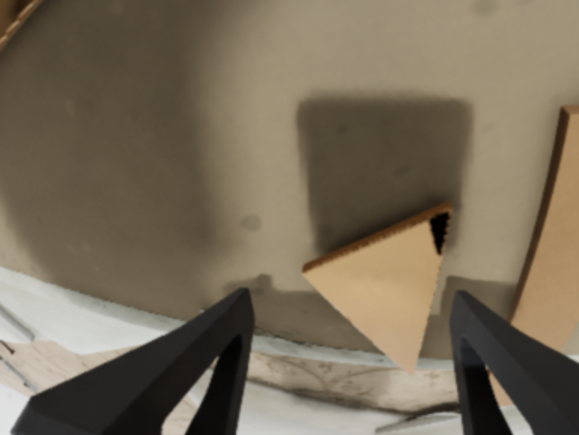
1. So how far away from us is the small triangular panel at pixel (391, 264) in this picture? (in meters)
Roughly 0.118 m.
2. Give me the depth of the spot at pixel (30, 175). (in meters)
Roughly 0.123 m.
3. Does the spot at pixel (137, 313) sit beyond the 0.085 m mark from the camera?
Yes.
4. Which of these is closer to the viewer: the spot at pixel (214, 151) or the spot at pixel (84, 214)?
The spot at pixel (214, 151).
